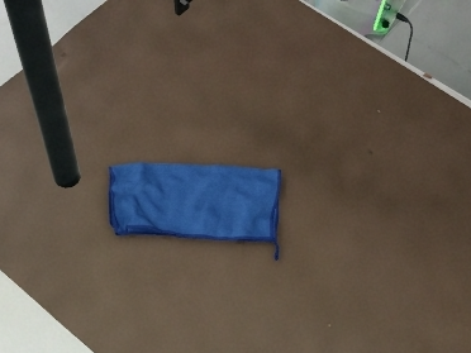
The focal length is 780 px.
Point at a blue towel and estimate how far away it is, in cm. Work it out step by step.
Position in the image: (151, 209)
Edges: (109, 200), (278, 215)
Span in pixels = sqrt((278 - 109)^2 + (215 - 200)^2) = 170 px
True span: about 28.8 cm
Depth = focal length * true span / span in pixels = 780 * 28.8 / 170 = 132.1 cm
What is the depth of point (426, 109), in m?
1.425
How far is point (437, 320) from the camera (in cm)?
124.3
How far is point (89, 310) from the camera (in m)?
1.251
